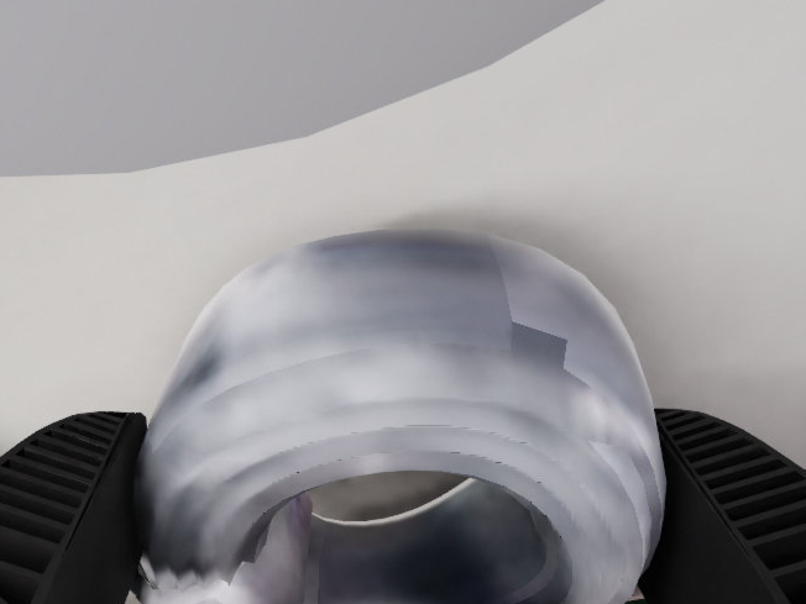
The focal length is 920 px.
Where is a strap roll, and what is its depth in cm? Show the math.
Location: (319, 364)
Endpoints: (133, 510), (653, 413)
Size in pixels = √((653 − 133)² + (510 − 413)²) = 529 px
True size ≈ 8.1 cm
Depth = focal length × true size / size in pixels = 920 × 8.1 / 529 = 14.1 cm
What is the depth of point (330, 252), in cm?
14.3
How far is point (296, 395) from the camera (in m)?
0.13
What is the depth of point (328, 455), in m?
0.13
